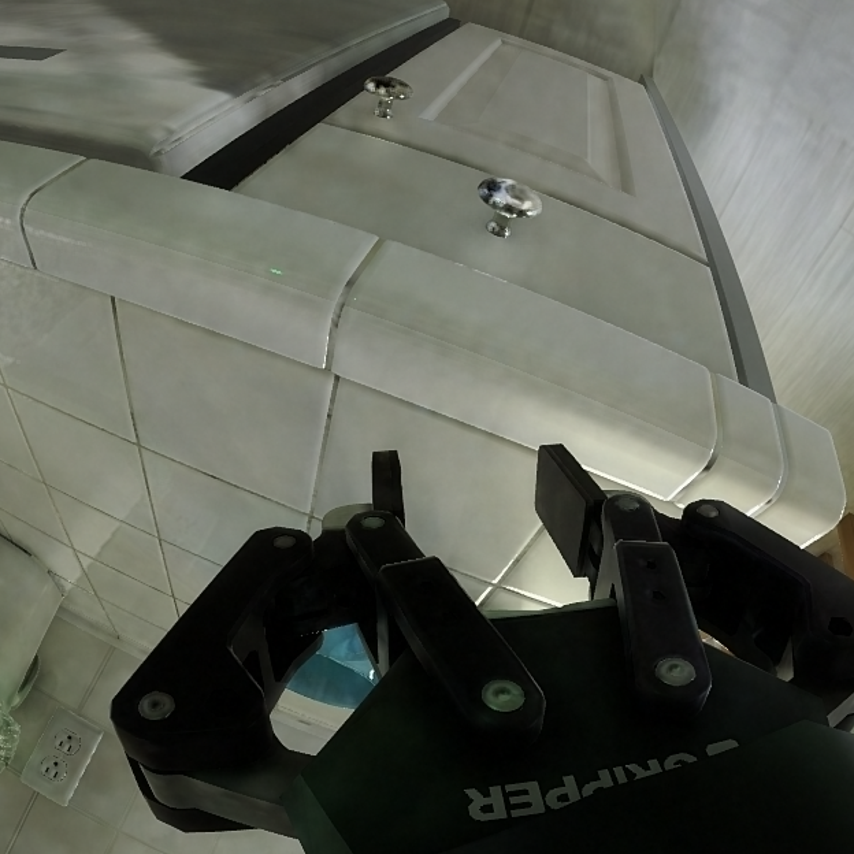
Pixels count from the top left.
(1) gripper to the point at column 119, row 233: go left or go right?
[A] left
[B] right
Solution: [A]
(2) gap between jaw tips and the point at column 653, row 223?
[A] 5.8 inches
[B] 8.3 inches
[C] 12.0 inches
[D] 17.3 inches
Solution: [C]
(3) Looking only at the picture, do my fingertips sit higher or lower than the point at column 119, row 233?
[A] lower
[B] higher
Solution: [A]
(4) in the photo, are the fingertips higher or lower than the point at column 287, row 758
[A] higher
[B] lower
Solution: [A]
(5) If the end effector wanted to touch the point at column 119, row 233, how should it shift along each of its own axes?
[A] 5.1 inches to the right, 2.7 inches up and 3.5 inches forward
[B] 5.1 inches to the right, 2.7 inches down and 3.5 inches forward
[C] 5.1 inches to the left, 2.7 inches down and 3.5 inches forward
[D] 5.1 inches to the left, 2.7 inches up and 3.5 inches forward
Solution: [D]
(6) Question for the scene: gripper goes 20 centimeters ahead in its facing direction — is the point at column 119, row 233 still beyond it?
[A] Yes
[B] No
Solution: [B]
